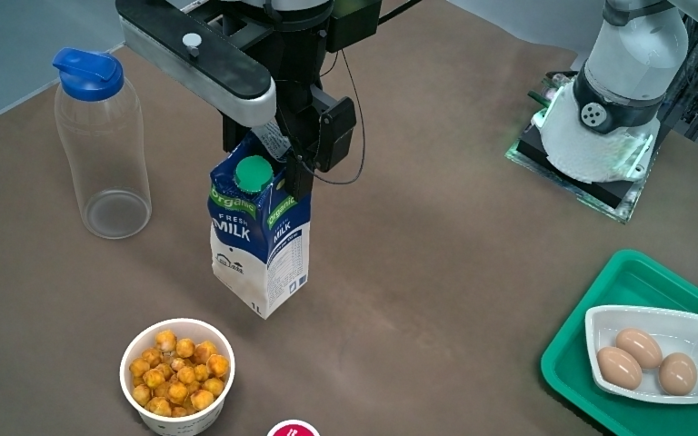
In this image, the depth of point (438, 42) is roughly 125.6 centimetres.
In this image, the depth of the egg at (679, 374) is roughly 84.9 centimetres.
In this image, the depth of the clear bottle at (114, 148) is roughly 78.7 centimetres.
